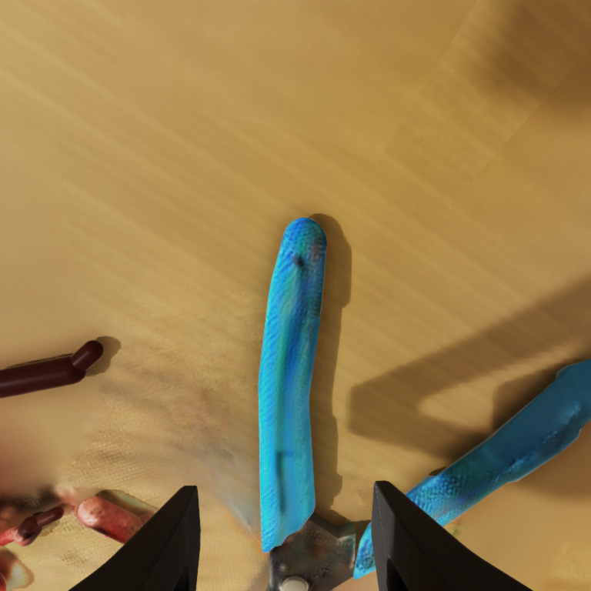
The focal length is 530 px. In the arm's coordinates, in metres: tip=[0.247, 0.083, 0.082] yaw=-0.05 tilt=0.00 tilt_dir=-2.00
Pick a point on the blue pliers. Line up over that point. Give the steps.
Blue pliers: at (284, 475)
Where the gripper would land: (284, 436)
Offset right in the image ≈ 0.000 m
Offset up in the image ≈ -0.012 m
Image right, in the arm's axes = (cos(yaw), sin(yaw)) = (cos(-0.05), sin(-0.05)) = (0.999, -0.050)
Image up, in the arm's axes = (-sin(yaw), cos(yaw)) = (0.050, 0.999)
Move = offset right × image right + offset up × image up = 0.000 × (0.999, -0.050) + (-0.012) × (0.050, 0.999) = (-0.001, -0.012) m
Goal = tip + move = (0.247, 0.083) + (-0.001, -0.012) = (0.246, 0.071) m
Length of the move = √((-0.001)² + (-0.012)²) = 0.012 m
Lined up before moving (within 0.02 m)? 0.012 < 0.02, so yes
